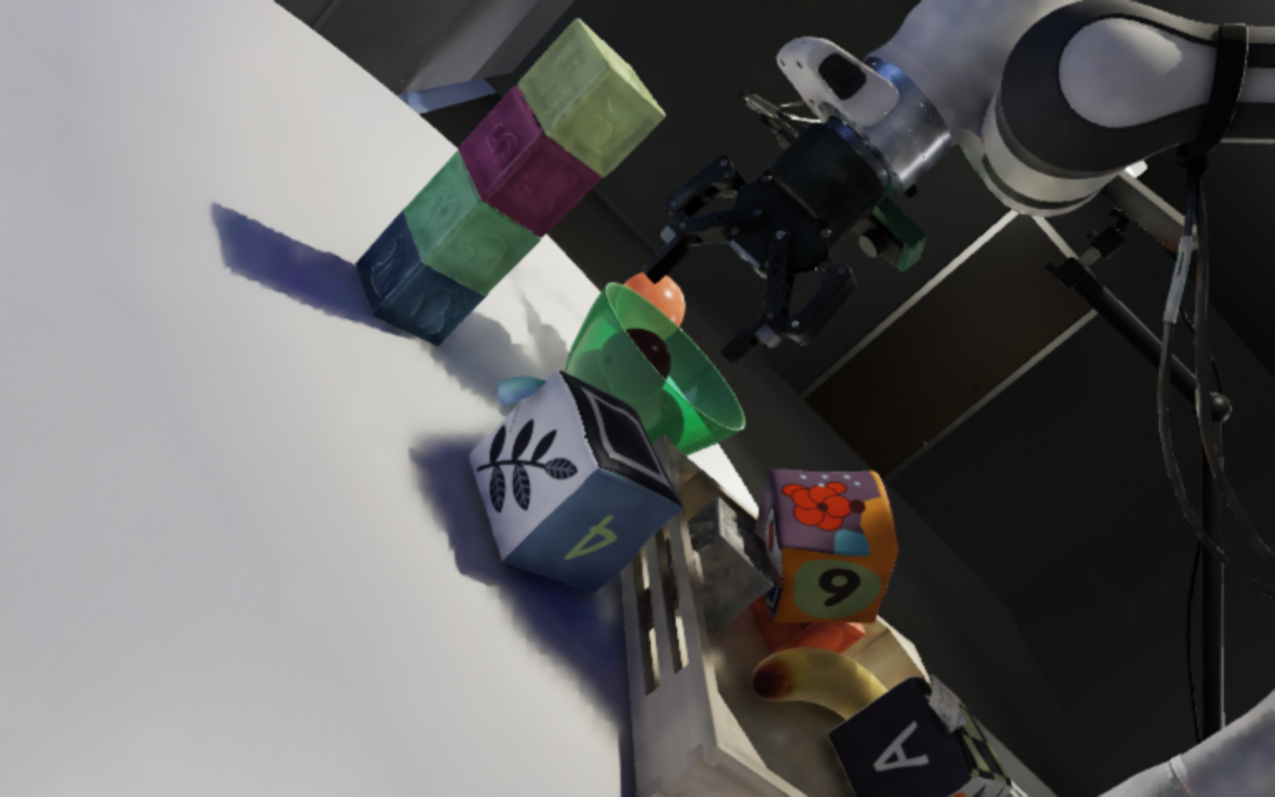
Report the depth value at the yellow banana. Looks like 608 millimetres.
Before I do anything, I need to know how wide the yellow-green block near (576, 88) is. I'd put it at 76 millimetres.
